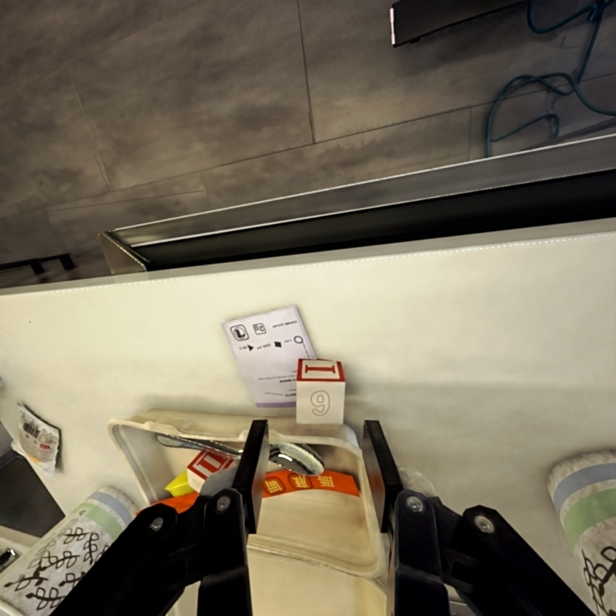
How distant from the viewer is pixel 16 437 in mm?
344

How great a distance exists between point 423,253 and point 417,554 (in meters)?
0.12

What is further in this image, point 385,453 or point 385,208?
point 385,208

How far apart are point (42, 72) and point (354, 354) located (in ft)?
5.56

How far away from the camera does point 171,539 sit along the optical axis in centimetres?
7.9

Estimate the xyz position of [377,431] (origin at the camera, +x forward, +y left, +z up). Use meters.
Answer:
(0.121, -0.031, -0.055)

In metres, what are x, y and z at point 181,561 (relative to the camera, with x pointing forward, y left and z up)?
(0.082, 0.038, -0.077)

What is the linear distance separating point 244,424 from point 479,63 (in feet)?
3.46

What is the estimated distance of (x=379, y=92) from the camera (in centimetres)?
81.5

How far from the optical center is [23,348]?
0.904 ft

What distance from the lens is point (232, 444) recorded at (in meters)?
0.24

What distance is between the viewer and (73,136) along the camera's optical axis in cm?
113.8

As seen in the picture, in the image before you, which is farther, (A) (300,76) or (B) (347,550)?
(A) (300,76)

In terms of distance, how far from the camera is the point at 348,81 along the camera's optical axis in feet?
2.71

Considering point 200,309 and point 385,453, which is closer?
point 385,453

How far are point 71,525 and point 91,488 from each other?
73 millimetres

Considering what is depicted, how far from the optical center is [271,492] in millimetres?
244
